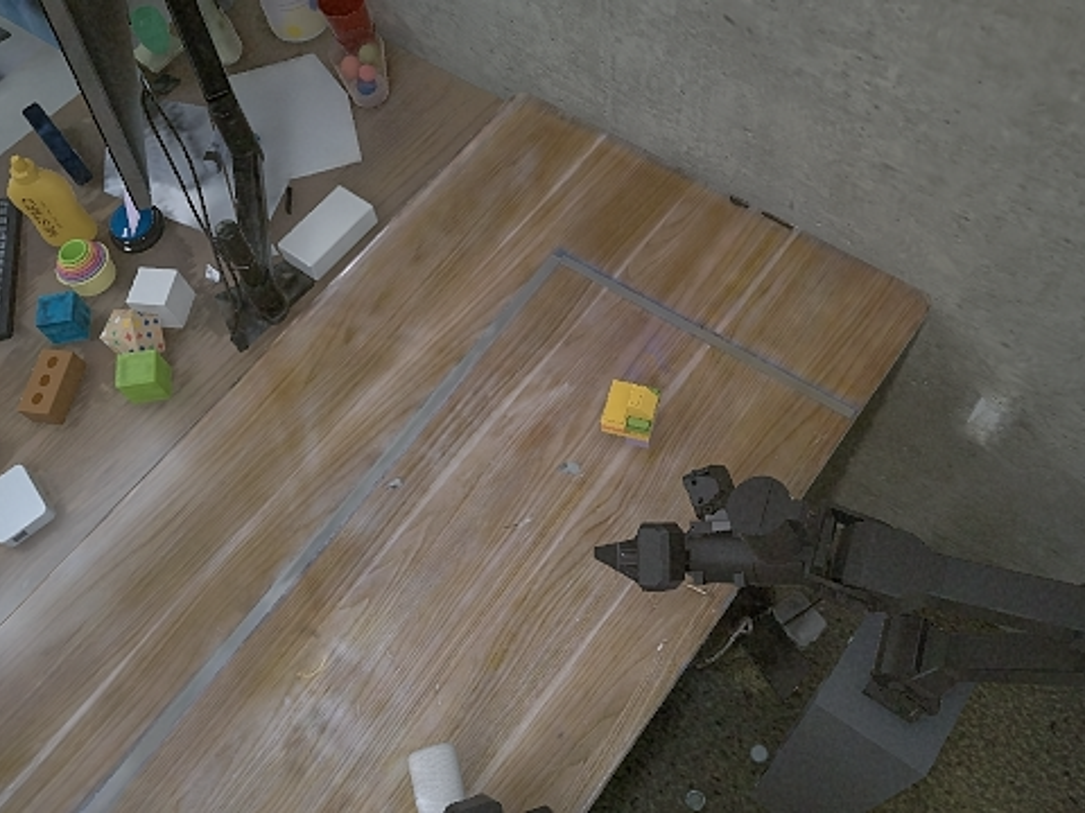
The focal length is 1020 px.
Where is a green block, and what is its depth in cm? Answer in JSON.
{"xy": [139, 385], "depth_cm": 146.2}
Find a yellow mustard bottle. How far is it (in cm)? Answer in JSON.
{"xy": [46, 186], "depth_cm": 153.4}
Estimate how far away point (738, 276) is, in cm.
146.3
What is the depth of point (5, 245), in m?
1.641
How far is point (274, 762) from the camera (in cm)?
119.9
